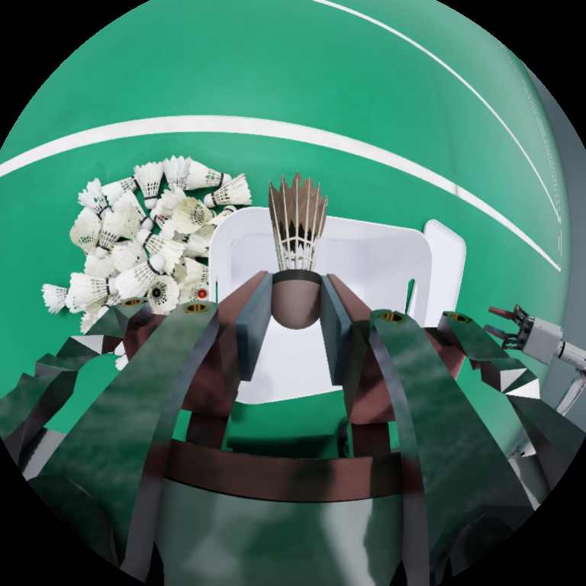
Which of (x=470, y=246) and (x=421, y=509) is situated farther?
(x=470, y=246)

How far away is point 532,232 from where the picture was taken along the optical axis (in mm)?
908

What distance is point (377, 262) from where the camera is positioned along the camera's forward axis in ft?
1.466

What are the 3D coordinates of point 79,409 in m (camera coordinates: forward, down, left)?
(0.345, 0.309, 0.567)

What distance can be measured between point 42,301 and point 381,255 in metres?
0.786

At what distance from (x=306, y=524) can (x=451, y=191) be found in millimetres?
835

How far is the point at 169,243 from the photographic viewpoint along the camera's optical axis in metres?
0.306

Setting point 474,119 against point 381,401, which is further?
point 474,119

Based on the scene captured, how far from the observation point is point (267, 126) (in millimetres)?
382

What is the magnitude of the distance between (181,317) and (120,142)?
1.752 ft

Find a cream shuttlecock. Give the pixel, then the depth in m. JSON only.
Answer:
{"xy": [180, 226], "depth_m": 0.325}

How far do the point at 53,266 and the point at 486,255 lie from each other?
4.544ft

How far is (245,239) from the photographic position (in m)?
0.408

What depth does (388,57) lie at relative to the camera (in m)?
0.416

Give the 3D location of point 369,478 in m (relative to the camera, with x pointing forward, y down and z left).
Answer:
(0.016, 0.018, -0.007)

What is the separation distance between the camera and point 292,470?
17mm

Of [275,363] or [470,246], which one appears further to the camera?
[470,246]

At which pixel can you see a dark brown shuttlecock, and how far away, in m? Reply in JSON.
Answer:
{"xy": [290, 217], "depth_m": 0.109}

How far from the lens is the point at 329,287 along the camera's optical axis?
88 millimetres
